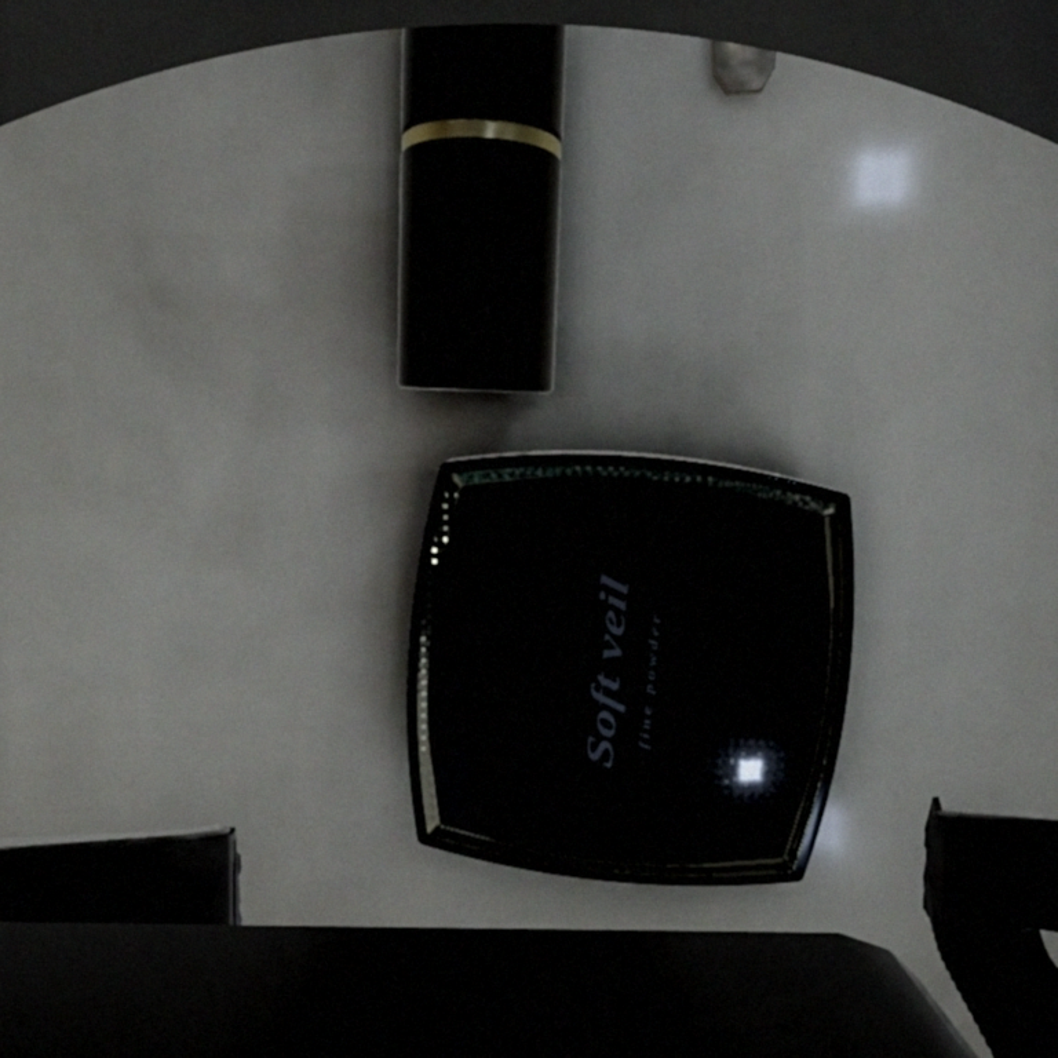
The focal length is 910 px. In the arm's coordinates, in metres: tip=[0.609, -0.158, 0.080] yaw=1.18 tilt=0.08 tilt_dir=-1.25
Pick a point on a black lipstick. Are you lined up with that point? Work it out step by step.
Black lipstick: at (489, 182)
Spot straight below the gripper: (585, 760)
Offset right in the image ≈ -0.015 m
Offset up in the image ≈ 0.086 m
Image right, in the arm's axes = (cos(yaw), sin(yaw)) = (cos(1.18), sin(1.18)) = (0.381, 0.925)
Image up, in the arm's axes = (-sin(yaw), cos(yaw)) = (-0.925, 0.381)
Move = offset right × image right + offset up × image up = -0.015 × (0.381, 0.925) + 0.086 × (-0.925, 0.381) = (-0.085, 0.019) m
Goal = tip + move = (0.609, -0.158) + (-0.085, 0.019) = (0.524, -0.139) m
Distance to move = √((-0.085)² + 0.019²) = 0.087 m
Lined up (within 0.02 m)? 0.087 ≥ 0.02, so no
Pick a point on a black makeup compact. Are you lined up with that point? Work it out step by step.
Black makeup compact: at (579, 675)
Spot straight below the gripper: (585, 760)
Offset right in the image ≈ -0.001 m
Offset up in the image ≈ 0.014 m
Image right, in the arm's axes = (cos(yaw), sin(yaw)) = (cos(1.18), sin(1.18)) = (0.381, 0.925)
Image up, in the arm's axes = (-sin(yaw), cos(yaw)) = (-0.925, 0.381)
Move = offset right × image right + offset up × image up = -0.001 × (0.381, 0.925) + 0.014 × (-0.925, 0.381) = (-0.013, 0.004) m
Goal = tip + move = (0.609, -0.158) + (-0.013, 0.004) = (0.596, -0.154) m
Distance to move = √((-0.013)² + 0.004²) = 0.014 m
Lined up (within 0.02 m)? 0.014 < 0.02, so yes
